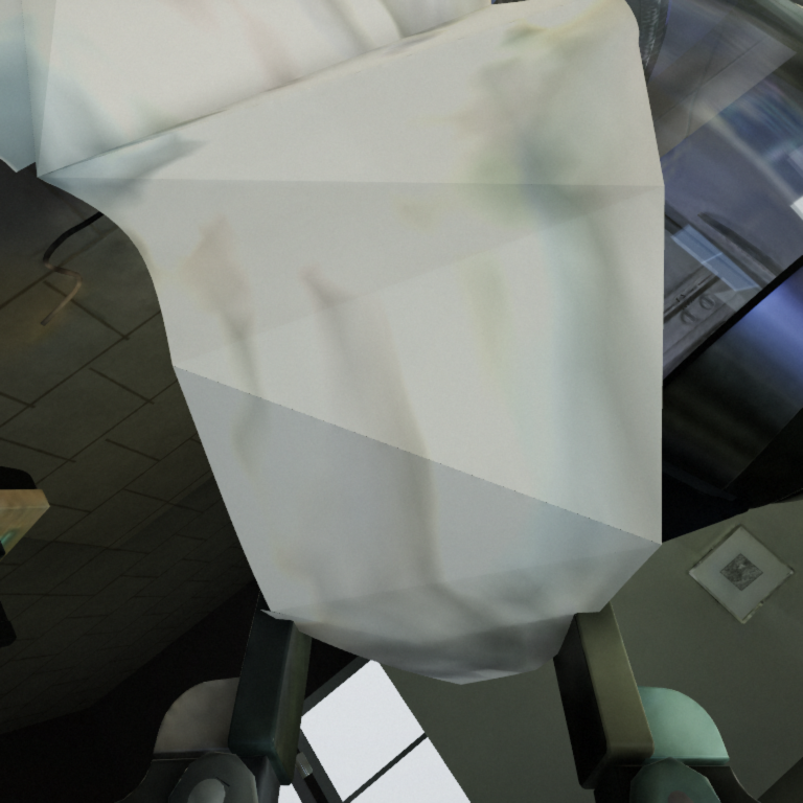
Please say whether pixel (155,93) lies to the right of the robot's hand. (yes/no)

no

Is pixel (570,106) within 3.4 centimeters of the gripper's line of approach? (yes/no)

no

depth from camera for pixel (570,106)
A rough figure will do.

11 centimeters

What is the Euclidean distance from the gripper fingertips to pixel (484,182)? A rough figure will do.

7 centimeters

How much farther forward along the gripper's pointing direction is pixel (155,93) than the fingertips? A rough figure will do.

4 centimeters

